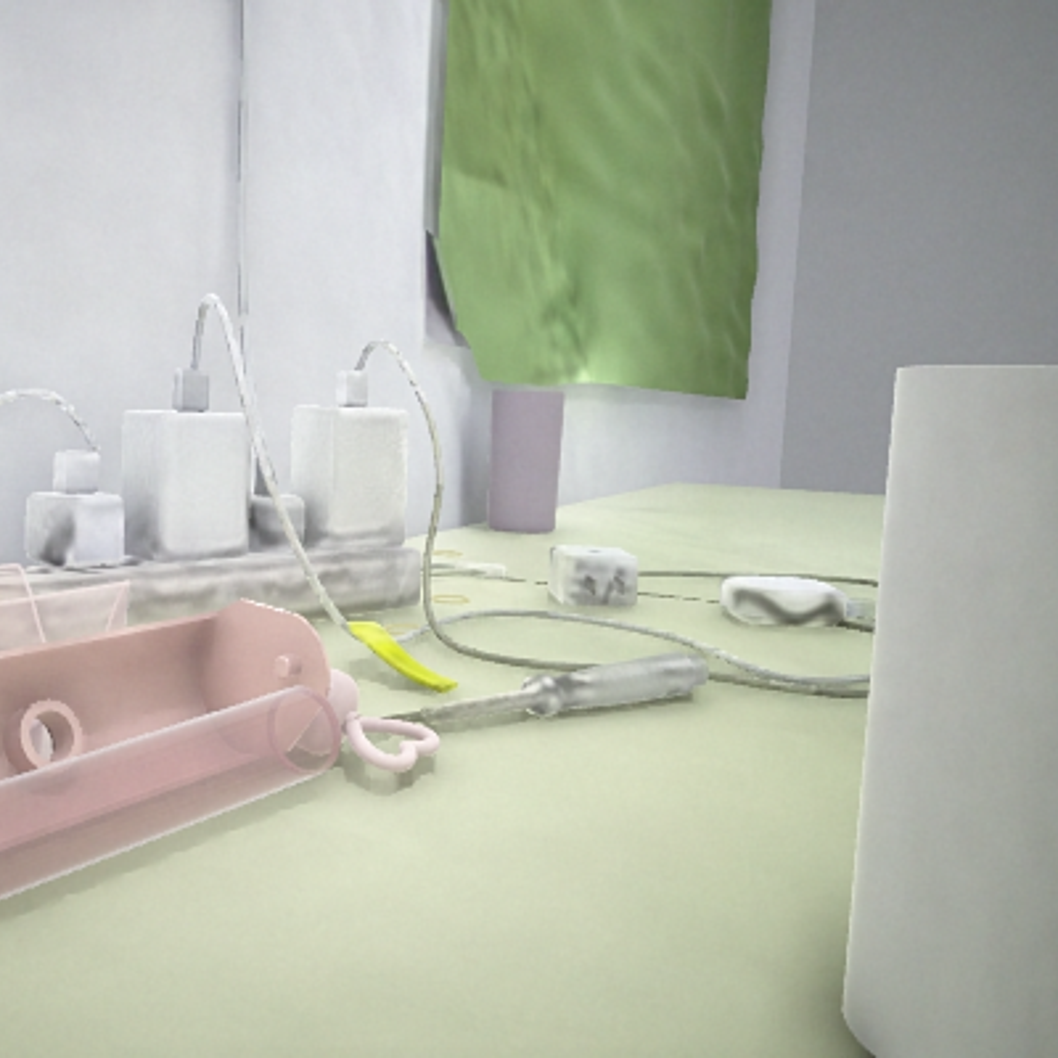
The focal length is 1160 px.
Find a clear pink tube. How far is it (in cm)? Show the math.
Position in the image: (67, 829)
Edge pixels: (97, 750), (135, 846)
Apparent size = sqrt((135 - 97)^2 + (846 - 750)^2) = 103 px
Real size: about 2.0 cm
Depth = focal length * real size / apparent size = 1160 * 2.0 / 103 = 22.5 cm
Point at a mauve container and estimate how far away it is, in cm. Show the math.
Position in the image: (535, 506)
Edge pixels: (489, 460), (560, 463)
Apparent size = sqrt((560 - 489)^2 + (463 - 460)^2) = 71 px
Real size: about 5.2 cm
Depth = focal length * real size / apparent size = 1160 * 5.2 / 71 = 85.0 cm
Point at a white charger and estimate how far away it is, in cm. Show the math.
Position in the image: (210, 495)
Edge pixels: (186, 368), (186, 560)
Apparent size = 560 - 368 = 192 px
Real size: about 7.5 cm
Depth = focal length * real size / apparent size = 1160 * 7.5 / 192 = 45.3 cm
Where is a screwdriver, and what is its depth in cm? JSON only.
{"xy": [665, 673], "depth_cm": 37.1}
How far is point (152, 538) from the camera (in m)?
0.45
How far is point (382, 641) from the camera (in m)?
0.39
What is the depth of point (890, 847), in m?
0.17
